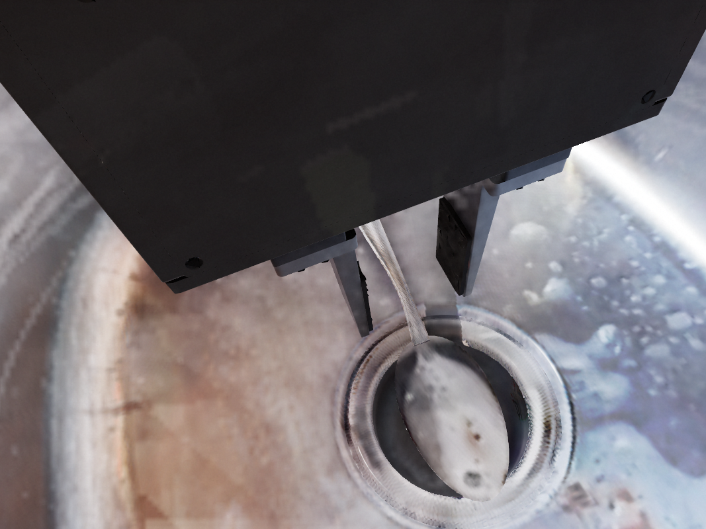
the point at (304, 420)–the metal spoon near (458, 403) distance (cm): 7
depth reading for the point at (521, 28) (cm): 11
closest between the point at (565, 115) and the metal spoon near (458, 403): point at (565, 115)
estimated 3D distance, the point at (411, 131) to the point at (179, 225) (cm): 6
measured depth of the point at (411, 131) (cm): 12
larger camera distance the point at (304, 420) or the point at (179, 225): point at (304, 420)
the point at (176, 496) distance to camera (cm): 21
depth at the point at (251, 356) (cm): 24
